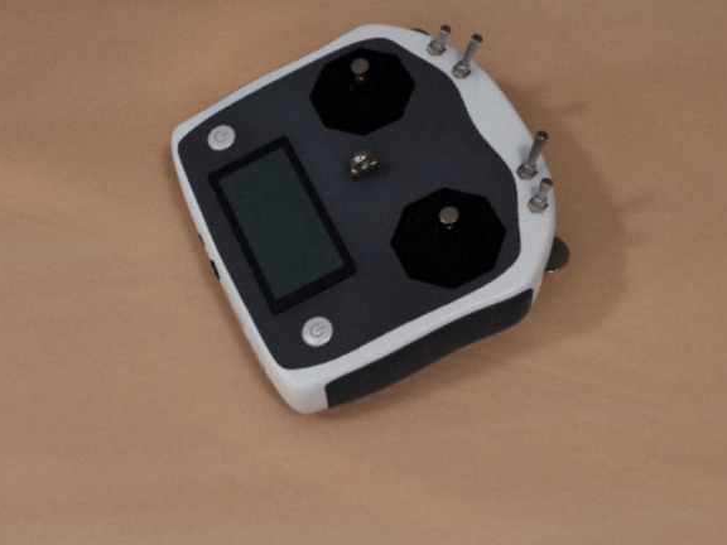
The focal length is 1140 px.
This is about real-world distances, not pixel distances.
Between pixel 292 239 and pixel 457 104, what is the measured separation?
10.5cm

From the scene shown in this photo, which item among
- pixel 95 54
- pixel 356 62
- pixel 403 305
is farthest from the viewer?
pixel 95 54

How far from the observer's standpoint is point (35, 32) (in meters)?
0.668

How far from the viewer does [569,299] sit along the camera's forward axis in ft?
1.862

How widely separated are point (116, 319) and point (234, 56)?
175mm

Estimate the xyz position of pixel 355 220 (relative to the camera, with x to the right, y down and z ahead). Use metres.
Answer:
(-0.004, -0.025, 0.536)

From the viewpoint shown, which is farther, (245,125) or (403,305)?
(245,125)

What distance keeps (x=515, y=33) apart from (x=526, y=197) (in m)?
0.157

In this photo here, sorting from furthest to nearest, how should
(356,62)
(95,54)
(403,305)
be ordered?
(95,54), (356,62), (403,305)

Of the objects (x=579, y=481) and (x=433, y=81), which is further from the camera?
(x=433, y=81)

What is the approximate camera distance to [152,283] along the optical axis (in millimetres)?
582

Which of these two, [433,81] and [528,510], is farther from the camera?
[433,81]

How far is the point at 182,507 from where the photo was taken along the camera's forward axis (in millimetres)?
524

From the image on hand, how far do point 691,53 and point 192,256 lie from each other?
29.6 centimetres

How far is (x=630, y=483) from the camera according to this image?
0.521m

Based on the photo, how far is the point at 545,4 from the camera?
66.0cm

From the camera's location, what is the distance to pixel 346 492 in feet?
1.721

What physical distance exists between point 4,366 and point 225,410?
115 millimetres

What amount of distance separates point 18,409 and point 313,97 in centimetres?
21.1

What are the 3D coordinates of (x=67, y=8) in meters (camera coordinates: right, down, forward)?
(-0.177, -0.158, 0.676)

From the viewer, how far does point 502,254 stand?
1.697ft

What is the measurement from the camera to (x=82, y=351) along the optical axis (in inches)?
22.25

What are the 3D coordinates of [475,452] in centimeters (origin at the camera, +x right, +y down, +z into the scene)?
(5.2, 8.3, 53.1)
